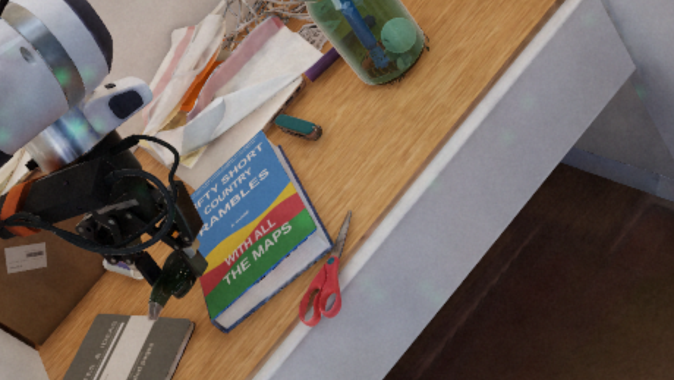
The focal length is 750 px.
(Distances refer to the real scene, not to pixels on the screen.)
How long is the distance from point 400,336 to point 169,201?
0.364m

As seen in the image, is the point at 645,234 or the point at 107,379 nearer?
the point at 107,379

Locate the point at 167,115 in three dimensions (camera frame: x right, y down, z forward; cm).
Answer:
(-26.1, -11.6, 113.4)

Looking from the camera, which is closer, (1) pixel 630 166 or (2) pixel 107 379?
(2) pixel 107 379

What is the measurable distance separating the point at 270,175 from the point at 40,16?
39.1cm

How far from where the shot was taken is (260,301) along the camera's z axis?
0.821 meters

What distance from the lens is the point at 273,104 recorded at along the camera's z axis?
3.393 ft

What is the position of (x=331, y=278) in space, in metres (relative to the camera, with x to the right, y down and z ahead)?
(-0.006, 0.090, 0.770)

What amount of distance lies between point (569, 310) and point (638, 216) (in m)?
0.228

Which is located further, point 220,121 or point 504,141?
point 220,121

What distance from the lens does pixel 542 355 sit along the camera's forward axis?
56.81 inches

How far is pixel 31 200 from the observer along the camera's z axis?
64.5 centimetres

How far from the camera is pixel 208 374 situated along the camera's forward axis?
0.804m

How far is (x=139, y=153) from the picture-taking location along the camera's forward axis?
1243 millimetres

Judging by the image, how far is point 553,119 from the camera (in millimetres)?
868

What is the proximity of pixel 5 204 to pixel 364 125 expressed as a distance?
0.433 metres

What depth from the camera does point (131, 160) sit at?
715 millimetres
